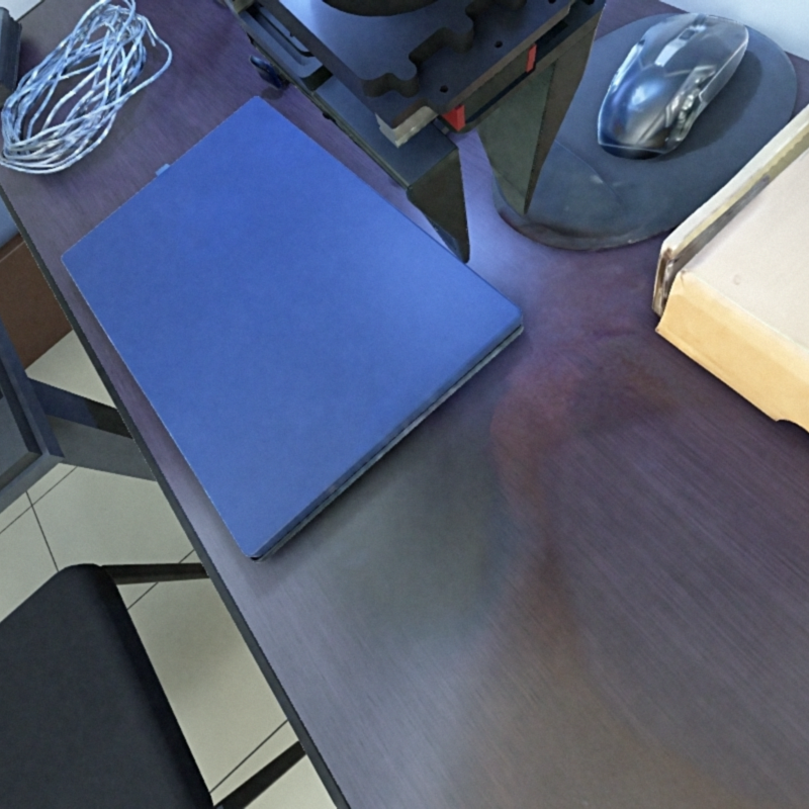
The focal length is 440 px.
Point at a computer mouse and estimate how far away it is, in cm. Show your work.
Position in the image: (667, 99)
Endpoints: (629, 53), (702, 110)
Size in the image = sqrt((702 - 629)^2 + (110 - 53)^2) = 93 px
Actual size: about 6.5 cm
Depth = focal length * actual size / size in the image = 440 * 6.5 / 93 = 30.8 cm
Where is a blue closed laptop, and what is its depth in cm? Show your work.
Position in the image: (372, 332)
Endpoints: (156, 414), (392, 204)
Size in the image = sqrt((392 - 156)^2 + (414 - 204)^2) = 316 px
Actual size: about 22.9 cm
Depth = focal length * actual size / size in the image = 440 * 22.9 / 316 = 31.9 cm
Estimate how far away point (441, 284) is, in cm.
30.1
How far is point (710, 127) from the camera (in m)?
0.315
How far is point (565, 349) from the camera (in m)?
0.289
